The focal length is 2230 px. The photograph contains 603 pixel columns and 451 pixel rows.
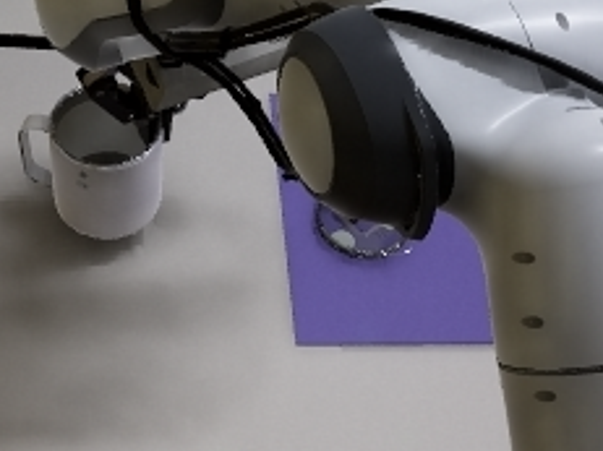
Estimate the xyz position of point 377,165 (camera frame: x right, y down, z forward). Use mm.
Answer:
(35, -28, 1056)

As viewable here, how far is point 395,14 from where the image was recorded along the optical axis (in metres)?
1.072

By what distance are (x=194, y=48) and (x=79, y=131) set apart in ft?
1.514

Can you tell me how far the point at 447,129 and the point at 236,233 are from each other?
760mm

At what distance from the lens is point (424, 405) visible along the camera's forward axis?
1.719 meters

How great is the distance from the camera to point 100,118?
1763 millimetres

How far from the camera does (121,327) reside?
5.686 feet

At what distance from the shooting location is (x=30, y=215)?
5.878ft

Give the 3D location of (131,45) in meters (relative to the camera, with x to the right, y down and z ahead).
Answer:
(-0.108, -0.115, 1.425)

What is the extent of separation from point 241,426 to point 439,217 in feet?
0.870

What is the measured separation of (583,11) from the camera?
1093 mm

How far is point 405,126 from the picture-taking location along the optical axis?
3.446 feet

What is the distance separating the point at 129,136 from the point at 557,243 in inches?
31.77

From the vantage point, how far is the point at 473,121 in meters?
1.057

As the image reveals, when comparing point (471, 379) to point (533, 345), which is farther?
point (471, 379)
